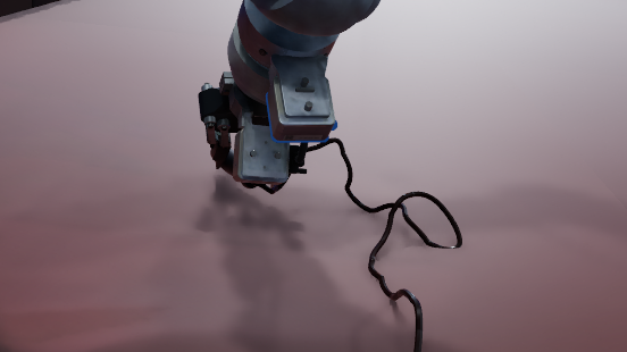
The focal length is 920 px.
Q: Point (x=139, y=296) and point (x=89, y=246): distance? Use mm.
A: 100
Q: Tell me how far into the scene point (x=58, y=183) sits, measured from the camera. Use mm.
A: 851
Q: Point (x=435, y=131): more than 2000 millimeters from the lens or not? True or false?
A: false
